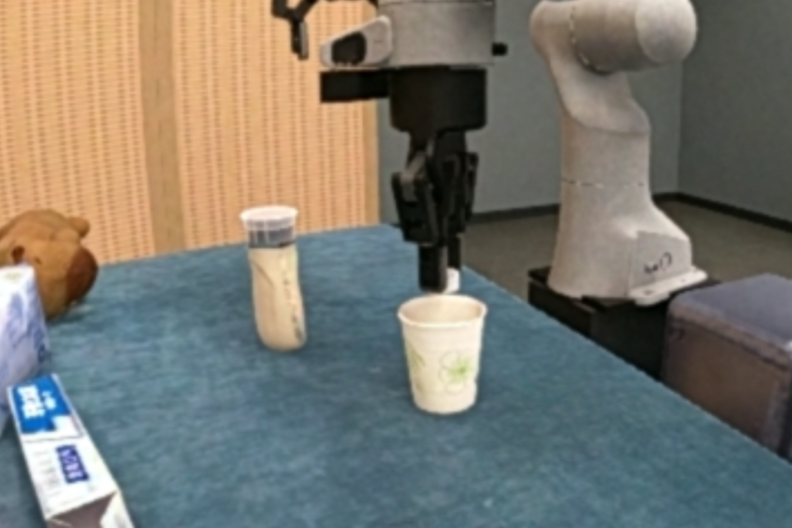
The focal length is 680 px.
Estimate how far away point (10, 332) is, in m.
0.56
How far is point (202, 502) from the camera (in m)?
0.45
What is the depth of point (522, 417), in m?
0.56
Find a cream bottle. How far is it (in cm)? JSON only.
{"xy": [274, 312], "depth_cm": 67.5}
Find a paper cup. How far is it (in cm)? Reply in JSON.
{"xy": [439, 383], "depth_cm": 55.9}
